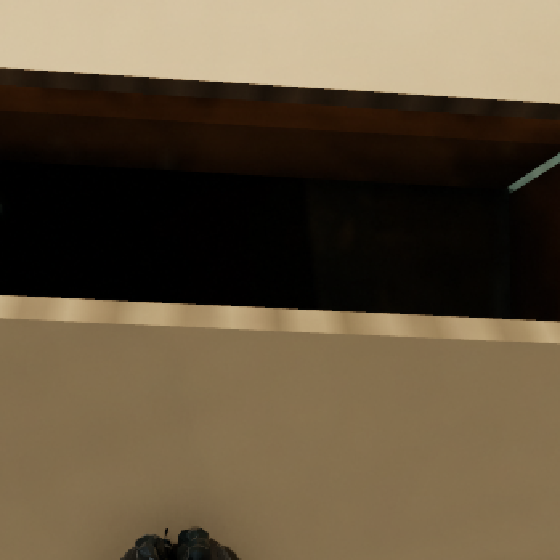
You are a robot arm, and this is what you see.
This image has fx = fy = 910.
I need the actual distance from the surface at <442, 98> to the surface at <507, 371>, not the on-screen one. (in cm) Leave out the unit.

4.0

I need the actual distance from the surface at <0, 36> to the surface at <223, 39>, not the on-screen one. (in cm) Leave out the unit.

2.7

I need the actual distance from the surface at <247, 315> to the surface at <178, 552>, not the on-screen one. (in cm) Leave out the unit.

2.6

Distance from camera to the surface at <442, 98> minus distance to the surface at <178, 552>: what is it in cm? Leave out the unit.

2.0

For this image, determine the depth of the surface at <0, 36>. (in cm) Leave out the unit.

10.5

